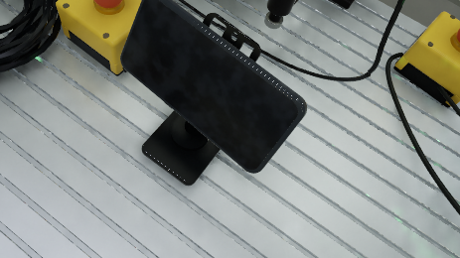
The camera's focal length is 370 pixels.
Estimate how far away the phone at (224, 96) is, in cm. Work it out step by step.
Real span ≈ 14.8 cm
Opposite edges: (131, 27), (284, 141)
Span in the image = sqrt((284 - 131)^2 + (141 - 27)^2) = 191 px
Depth = focal length * real span / span in the image = 370 * 14.8 / 191 = 28.7 cm
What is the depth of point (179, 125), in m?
0.34
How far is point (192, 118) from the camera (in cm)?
29.3
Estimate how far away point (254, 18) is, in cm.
43.8
